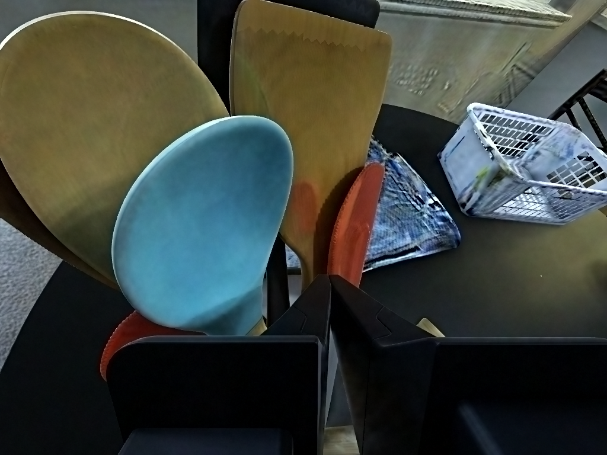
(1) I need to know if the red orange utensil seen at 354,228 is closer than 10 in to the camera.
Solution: yes
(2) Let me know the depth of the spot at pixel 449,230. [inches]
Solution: The camera is 16.8 in from the spot at pixel 449,230.
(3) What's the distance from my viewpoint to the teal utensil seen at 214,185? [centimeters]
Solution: Maybe 7.3 cm.
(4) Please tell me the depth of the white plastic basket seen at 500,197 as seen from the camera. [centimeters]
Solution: It's about 42.3 cm away.
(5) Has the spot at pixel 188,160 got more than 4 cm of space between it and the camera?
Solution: yes
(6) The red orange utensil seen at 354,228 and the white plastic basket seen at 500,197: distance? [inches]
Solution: Estimated: 16.3 in.
